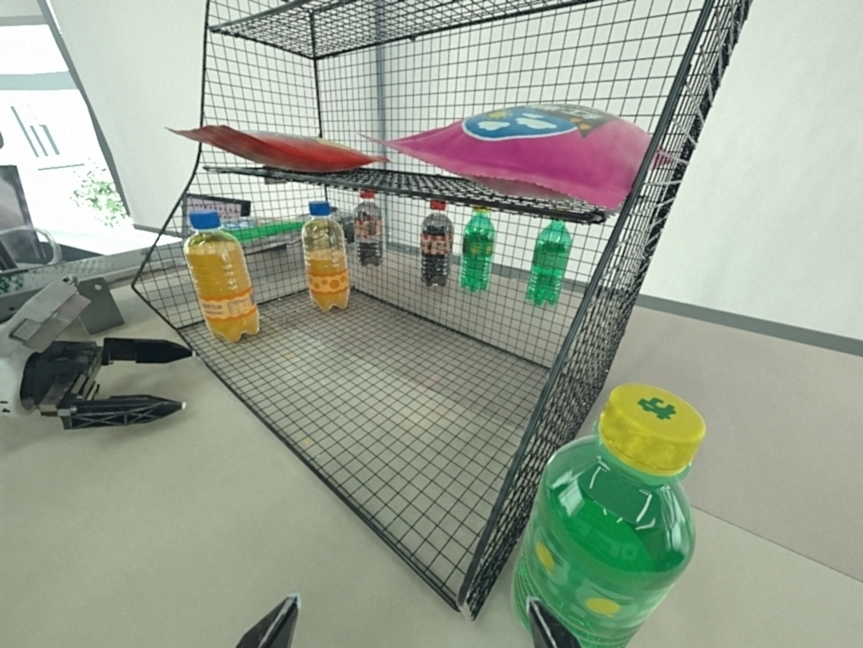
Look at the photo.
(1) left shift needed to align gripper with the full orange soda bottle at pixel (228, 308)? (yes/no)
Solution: Yes
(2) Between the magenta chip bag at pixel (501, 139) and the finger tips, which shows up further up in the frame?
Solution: The magenta chip bag at pixel (501, 139)
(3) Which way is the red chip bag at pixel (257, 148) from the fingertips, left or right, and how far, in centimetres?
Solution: 16.7 cm left
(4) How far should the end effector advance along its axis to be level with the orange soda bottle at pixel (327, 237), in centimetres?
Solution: 39.7 cm
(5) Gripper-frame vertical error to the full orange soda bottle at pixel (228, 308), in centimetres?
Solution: 4.2 cm up
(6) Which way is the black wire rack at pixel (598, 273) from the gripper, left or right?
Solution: Right
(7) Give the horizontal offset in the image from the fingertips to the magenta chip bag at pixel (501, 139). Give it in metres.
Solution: 0.042 m right
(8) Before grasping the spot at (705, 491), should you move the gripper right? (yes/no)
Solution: Yes
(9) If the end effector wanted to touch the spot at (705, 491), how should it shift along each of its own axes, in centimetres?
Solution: 22.8 cm right, 8.0 cm down and 14.6 cm forward
